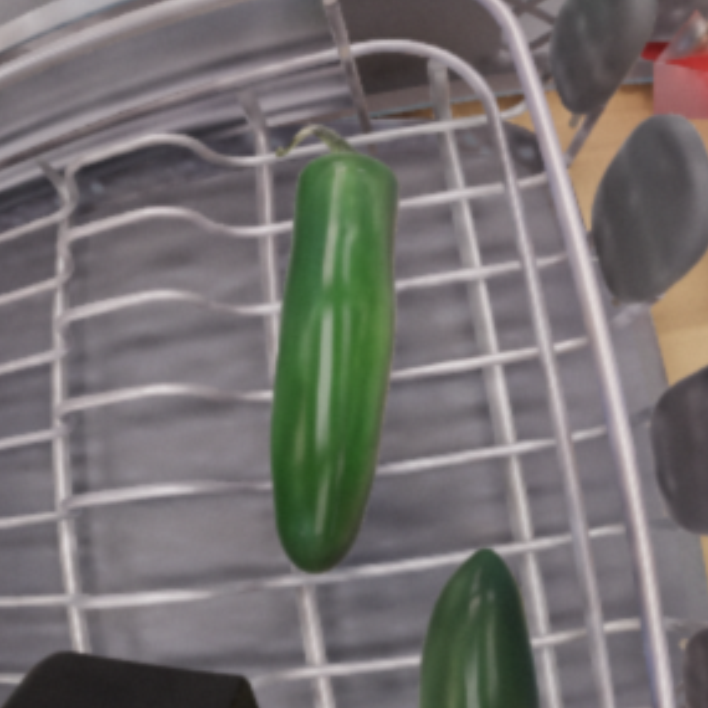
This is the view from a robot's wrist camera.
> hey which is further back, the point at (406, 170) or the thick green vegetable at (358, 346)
point at (406, 170)
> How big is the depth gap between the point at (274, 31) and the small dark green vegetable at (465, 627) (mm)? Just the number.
78
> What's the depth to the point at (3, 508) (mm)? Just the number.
243
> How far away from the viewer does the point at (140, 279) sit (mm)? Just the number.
263
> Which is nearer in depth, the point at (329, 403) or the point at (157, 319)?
point at (329, 403)
